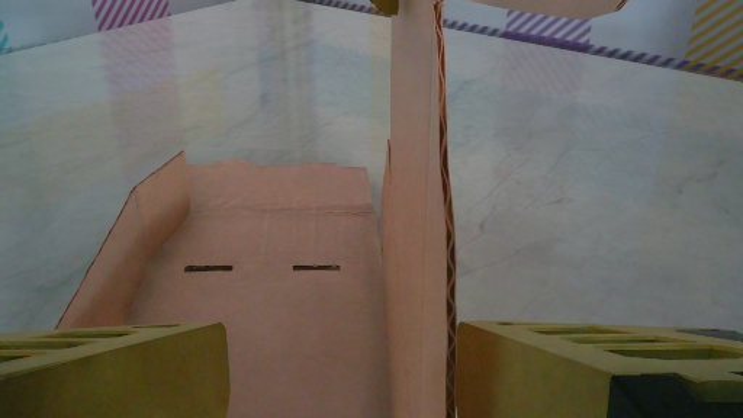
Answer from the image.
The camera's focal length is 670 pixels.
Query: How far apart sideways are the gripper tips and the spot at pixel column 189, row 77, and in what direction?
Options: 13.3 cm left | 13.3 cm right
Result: 13.3 cm left
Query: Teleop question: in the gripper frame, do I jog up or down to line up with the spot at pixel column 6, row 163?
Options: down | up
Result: down
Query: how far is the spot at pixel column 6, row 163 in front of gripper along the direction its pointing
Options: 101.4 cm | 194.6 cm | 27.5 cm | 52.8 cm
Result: 27.5 cm
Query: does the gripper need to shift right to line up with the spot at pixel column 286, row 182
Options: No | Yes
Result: No
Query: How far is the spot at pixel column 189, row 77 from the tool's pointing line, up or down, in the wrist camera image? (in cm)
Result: 1.4 cm up.
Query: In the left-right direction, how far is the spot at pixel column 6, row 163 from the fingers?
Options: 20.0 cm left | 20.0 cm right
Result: 20.0 cm left
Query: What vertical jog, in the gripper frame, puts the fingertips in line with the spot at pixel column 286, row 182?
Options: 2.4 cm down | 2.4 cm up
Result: 2.4 cm down
